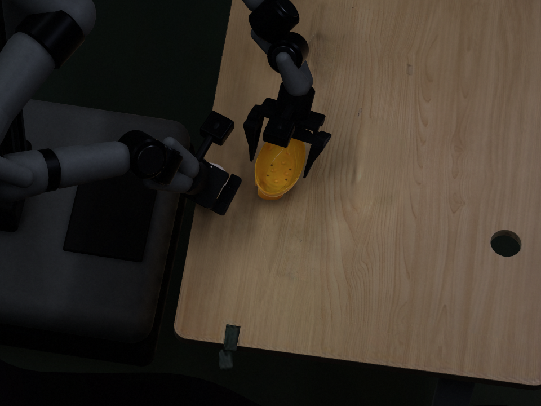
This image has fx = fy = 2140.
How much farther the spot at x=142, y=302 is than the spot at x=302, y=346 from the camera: 0.54 meters.
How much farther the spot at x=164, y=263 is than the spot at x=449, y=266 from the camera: 0.53 meters.
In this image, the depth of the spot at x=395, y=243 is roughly 3.49 meters.
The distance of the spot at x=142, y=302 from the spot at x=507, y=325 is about 0.79 meters.
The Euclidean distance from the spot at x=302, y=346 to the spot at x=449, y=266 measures 0.28 meters.
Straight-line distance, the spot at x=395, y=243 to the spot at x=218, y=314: 0.32 meters.
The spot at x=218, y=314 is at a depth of 3.41 meters.
